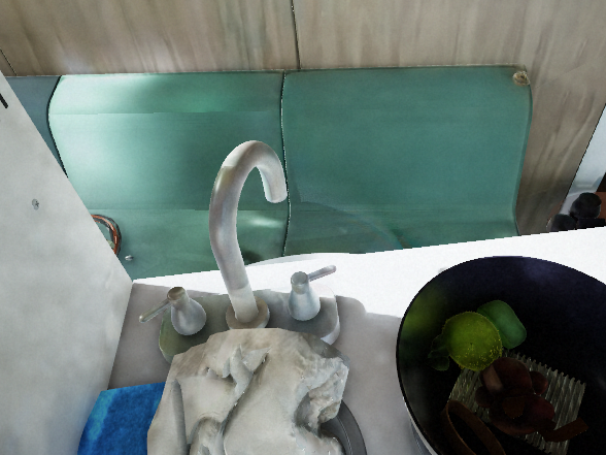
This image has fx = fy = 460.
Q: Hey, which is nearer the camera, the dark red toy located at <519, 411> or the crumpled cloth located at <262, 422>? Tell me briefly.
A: Should be the dark red toy.
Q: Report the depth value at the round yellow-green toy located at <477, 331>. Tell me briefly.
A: 12.4 inches, roughly.
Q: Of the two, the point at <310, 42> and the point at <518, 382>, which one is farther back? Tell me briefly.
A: The point at <310, 42>.
